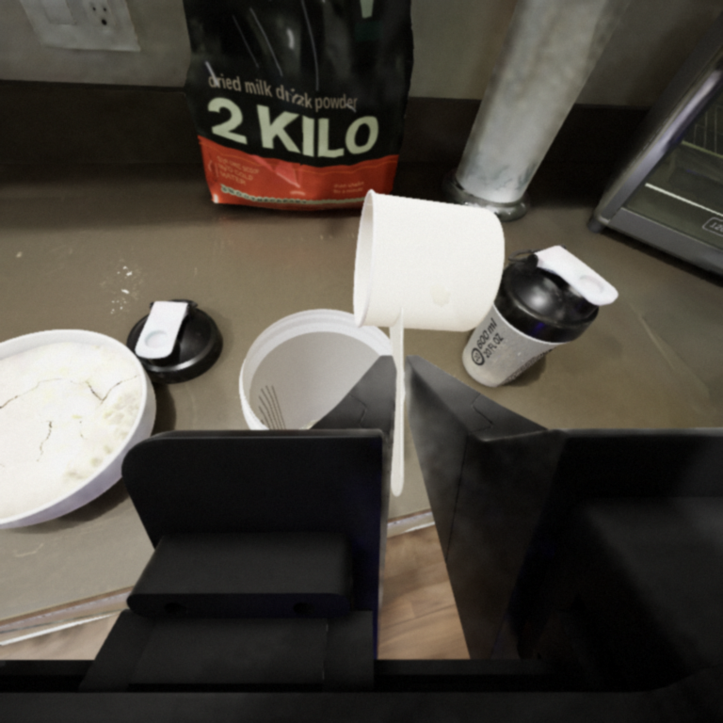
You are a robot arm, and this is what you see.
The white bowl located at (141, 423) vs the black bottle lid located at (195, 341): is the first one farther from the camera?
Nope

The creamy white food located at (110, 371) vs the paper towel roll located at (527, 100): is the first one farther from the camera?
Nope

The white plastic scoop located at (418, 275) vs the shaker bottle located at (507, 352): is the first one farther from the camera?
Nope

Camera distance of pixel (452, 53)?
55.9 centimetres

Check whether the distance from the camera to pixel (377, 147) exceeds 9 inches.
Yep

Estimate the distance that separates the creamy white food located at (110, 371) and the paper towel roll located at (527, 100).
60.8 centimetres

